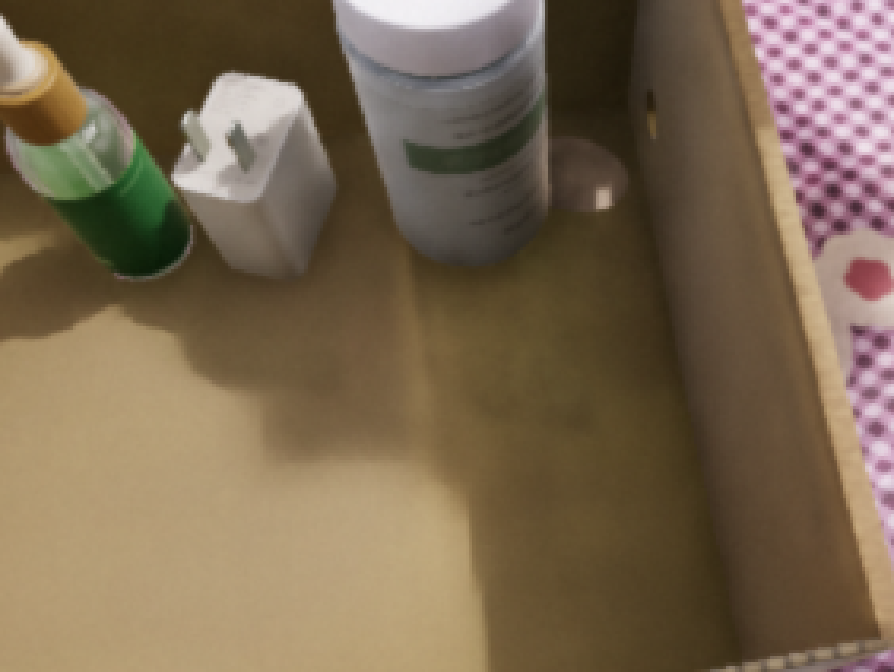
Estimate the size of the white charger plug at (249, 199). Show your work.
True size ≈ 5.7 cm
Opposite edges: (236, 268), (273, 79)
Apparent size = √((273 − 236)² + (268 − 79)²) = 193 px
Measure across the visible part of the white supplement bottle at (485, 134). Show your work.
True size ≈ 4.8 cm
Opposite edges: (374, 146), (548, 128)
Apparent size = √((548 − 374)² + (146 − 128)²) = 175 px
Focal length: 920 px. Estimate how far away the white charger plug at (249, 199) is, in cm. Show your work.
Distance = focal length × true size / apparent size = 920 × 5.7 / 193 = 27.2 cm
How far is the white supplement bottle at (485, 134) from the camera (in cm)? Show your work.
Distance = focal length × true size / apparent size = 920 × 4.8 / 175 = 25.2 cm
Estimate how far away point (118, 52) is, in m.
0.27
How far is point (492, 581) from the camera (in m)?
0.26
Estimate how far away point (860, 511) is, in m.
0.16
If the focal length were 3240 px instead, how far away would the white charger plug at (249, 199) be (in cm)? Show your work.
Distance = focal length × true size / apparent size = 3240 × 5.7 / 193 = 95.7 cm
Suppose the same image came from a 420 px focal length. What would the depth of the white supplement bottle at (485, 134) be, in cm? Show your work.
Distance = focal length × true size / apparent size = 420 × 4.8 / 175 = 11.5 cm
